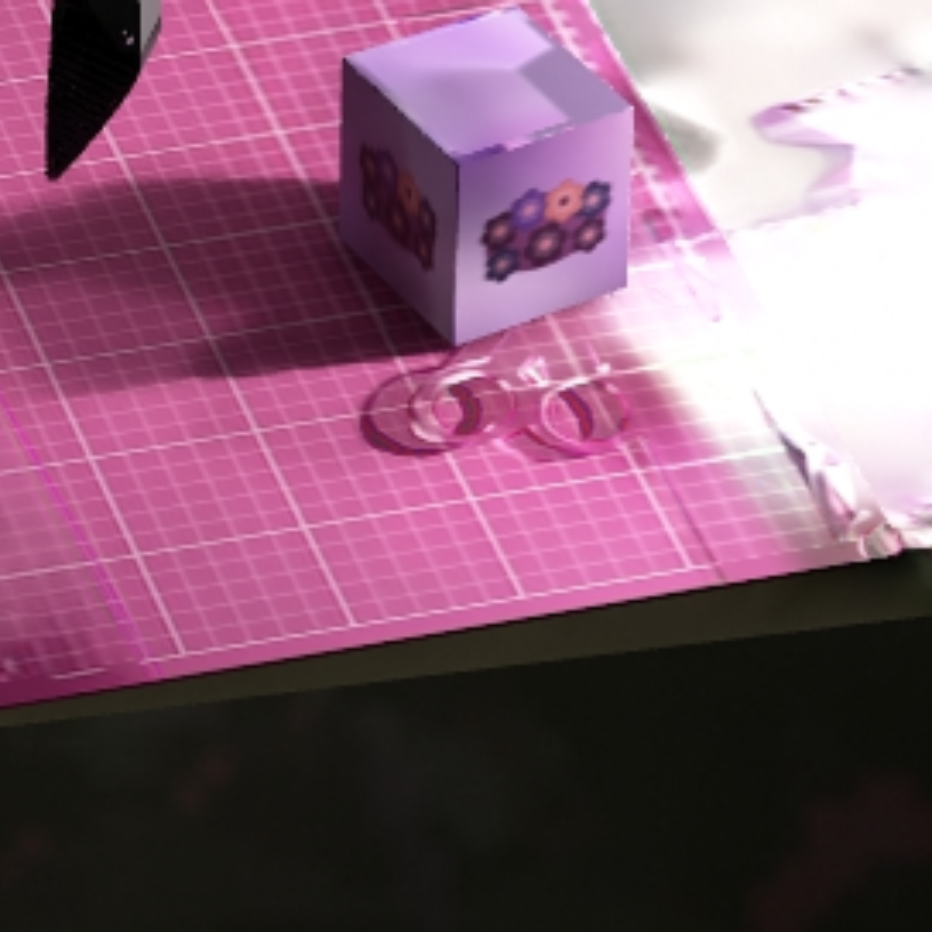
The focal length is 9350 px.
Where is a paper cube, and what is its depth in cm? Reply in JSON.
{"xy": [471, 244], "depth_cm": 272.1}
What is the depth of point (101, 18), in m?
2.629
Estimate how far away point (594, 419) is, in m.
2.710
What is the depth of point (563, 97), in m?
2.728
